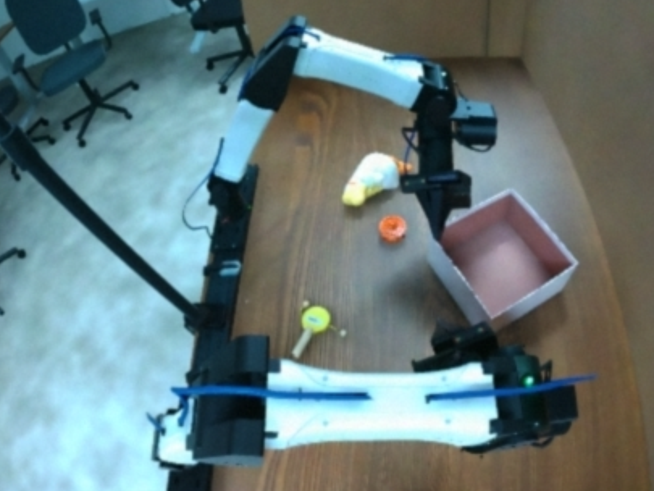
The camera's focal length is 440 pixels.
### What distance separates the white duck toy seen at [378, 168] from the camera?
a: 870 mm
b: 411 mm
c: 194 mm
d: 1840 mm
a

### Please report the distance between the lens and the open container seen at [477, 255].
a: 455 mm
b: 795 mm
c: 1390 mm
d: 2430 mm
b

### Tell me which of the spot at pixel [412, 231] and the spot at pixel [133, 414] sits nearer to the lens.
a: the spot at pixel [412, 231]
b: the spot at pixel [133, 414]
a

